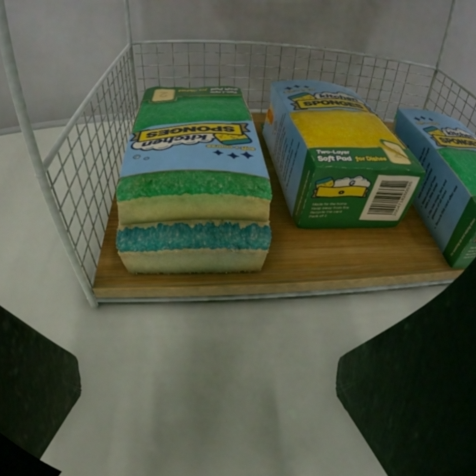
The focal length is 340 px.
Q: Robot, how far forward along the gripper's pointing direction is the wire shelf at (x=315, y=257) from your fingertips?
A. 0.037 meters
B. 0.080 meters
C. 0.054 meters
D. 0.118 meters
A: B. 0.080 meters
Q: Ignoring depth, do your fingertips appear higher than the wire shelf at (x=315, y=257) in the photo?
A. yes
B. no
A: B. no
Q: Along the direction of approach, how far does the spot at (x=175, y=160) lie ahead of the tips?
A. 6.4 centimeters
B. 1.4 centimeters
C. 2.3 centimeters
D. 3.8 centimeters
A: A. 6.4 centimeters
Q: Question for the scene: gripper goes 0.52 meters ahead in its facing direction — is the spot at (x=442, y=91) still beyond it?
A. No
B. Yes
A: A. No
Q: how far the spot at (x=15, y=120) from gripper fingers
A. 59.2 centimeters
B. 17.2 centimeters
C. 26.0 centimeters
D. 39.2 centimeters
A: D. 39.2 centimeters
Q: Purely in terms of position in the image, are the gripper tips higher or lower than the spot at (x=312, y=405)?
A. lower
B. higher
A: B. higher
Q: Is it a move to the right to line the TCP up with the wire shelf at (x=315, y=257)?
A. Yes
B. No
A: A. Yes
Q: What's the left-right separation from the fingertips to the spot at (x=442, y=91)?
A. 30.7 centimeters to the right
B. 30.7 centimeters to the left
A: A. 30.7 centimeters to the right
